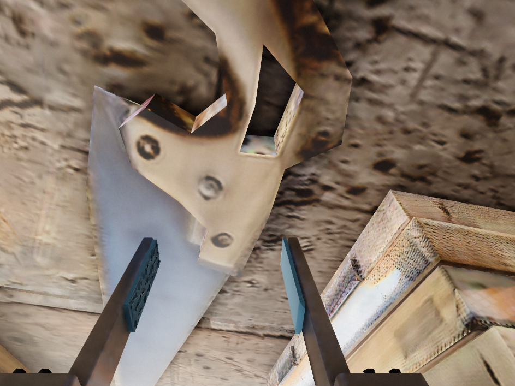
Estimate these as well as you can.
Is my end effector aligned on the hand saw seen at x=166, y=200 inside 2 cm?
no
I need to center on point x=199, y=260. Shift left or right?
left
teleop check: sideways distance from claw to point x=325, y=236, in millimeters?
right: 71
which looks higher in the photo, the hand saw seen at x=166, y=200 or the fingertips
the hand saw seen at x=166, y=200
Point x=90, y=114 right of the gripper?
no
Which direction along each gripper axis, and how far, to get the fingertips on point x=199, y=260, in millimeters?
left: 15; down: 11; forward: 6
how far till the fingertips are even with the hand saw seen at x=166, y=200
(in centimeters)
0.9
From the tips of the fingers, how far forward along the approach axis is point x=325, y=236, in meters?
0.024
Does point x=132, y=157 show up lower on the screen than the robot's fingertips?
no
